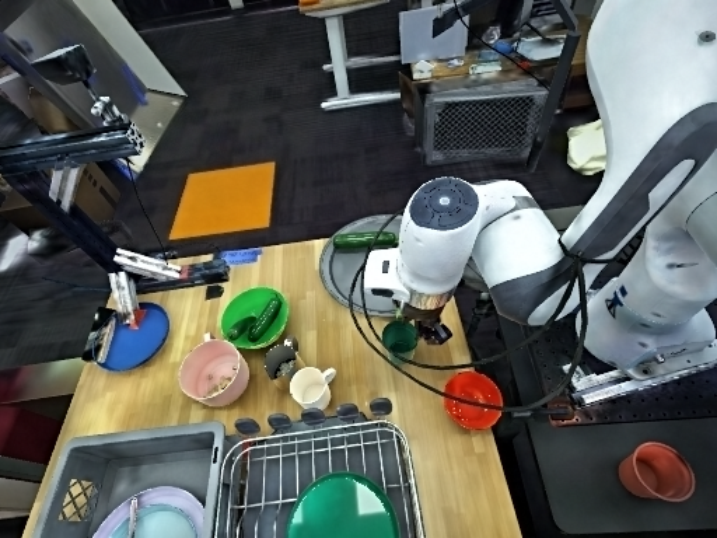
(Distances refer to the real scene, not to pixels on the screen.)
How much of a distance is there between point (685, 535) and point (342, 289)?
131.8cm

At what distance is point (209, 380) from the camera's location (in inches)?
32.88

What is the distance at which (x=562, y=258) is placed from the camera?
35.1cm

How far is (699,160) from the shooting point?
0.923 ft

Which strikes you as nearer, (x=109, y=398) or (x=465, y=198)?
(x=465, y=198)

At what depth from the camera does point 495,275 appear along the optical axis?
411 millimetres

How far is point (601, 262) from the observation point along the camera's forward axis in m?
0.344

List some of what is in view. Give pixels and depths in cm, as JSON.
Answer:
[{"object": "salmon cup", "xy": [654, 475], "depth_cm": 61.5}, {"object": "pink container", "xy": [224, 355], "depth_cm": 84.9}, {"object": "blue plate", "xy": [139, 350], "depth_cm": 89.9}, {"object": "dish rack", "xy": [308, 460], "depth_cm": 70.1}, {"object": "white mug", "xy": [317, 390], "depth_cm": 79.6}, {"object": "purple plate", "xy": [186, 503], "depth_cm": 69.3}]

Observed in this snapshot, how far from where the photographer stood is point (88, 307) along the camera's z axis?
190.8cm

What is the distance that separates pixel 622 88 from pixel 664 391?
65.1 cm

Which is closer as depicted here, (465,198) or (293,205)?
(465,198)

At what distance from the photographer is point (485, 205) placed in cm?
39.2

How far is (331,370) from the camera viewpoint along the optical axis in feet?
2.456

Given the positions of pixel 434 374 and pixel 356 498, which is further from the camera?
pixel 434 374

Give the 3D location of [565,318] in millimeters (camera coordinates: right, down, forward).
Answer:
(438, 105, 785)

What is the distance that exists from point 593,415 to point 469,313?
997 mm

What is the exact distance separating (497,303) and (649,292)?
293mm

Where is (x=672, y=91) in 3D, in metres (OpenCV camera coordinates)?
(0.219, -0.124, 0.259)
